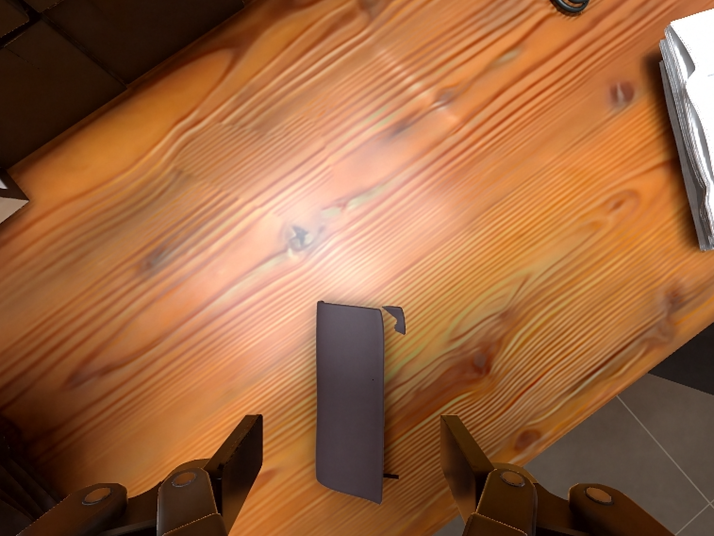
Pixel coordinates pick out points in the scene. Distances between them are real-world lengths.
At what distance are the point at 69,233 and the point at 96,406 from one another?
0.12 m

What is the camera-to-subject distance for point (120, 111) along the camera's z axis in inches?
8.05

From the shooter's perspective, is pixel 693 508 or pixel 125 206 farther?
pixel 693 508

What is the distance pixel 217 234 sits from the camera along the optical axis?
20.4cm

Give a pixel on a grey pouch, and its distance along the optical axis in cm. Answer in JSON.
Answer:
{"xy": [350, 444], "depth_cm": 18.6}

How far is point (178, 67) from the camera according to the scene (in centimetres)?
20.5

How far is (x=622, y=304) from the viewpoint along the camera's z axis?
20.6cm

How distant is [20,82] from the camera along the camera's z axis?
164 mm

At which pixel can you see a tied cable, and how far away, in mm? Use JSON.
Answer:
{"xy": [566, 8], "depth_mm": 205}

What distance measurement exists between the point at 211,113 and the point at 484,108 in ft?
0.61

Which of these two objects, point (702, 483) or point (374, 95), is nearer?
point (374, 95)

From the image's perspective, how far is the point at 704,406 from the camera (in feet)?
3.05

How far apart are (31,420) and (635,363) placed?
0.41m

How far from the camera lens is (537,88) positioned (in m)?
0.21

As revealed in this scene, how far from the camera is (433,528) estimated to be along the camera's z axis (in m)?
0.20

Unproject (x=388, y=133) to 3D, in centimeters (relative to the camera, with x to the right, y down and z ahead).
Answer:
(2.2, -9.3, 20.6)

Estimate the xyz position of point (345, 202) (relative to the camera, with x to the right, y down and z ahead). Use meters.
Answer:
(-0.008, -0.045, 0.205)

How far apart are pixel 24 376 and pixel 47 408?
2.6cm
